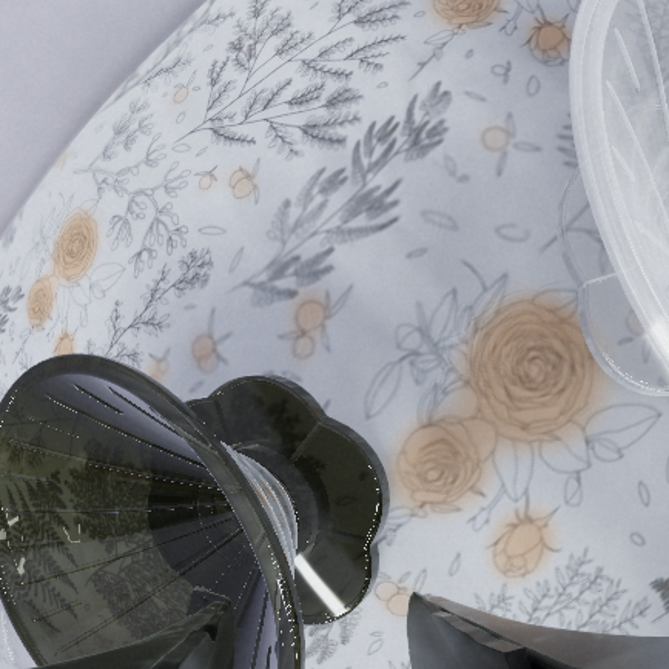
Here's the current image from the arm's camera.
The spot at (241, 247) vs the spot at (225, 635), which is nearer the lens? Answer: the spot at (225, 635)
For this image, determine the depth of the spot at (119, 302). Report lengths in cm. Answer: approx. 19.9 centimeters
How far is the spot at (447, 193) from me, looking through this camera (cm)? Answer: approx. 14.9 centimeters
20 centimeters: is the spot at (457, 319) farther than that from the camera? Yes or no? Answer: no
How far apart are the spot at (225, 635) and the spot at (235, 330) in real space, point to point (cm)? Answer: approx. 11.8 centimeters
In terms of depth, which comes first from the camera: the spot at (235, 330) or the spot at (521, 216)? Answer: the spot at (521, 216)
Taking depth into account, what's the distance between the spot at (241, 247) and the spot at (447, 193) (cm)? Answer: approx. 8.1 centimeters
